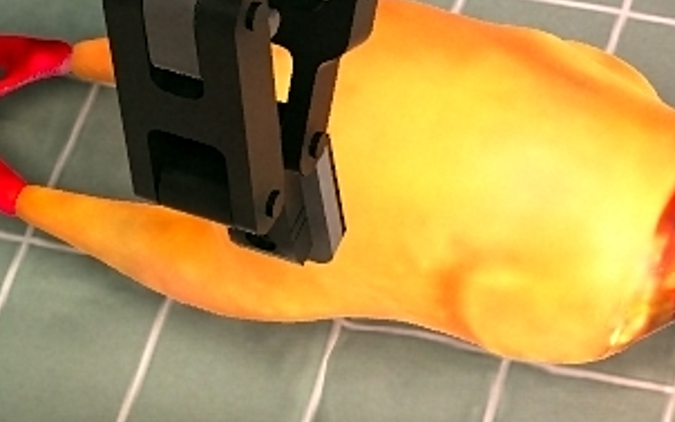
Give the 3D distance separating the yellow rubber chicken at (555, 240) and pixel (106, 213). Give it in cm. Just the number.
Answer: 11.3
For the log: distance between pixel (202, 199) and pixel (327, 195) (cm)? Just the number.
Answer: 4.1
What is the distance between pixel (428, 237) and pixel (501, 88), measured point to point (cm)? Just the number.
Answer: 3.5
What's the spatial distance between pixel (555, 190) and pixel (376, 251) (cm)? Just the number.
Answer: 4.0
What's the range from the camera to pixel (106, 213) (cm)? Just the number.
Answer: 62.0
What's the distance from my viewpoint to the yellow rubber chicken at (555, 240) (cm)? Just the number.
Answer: 56.5
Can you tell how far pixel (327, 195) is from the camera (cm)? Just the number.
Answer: 51.2
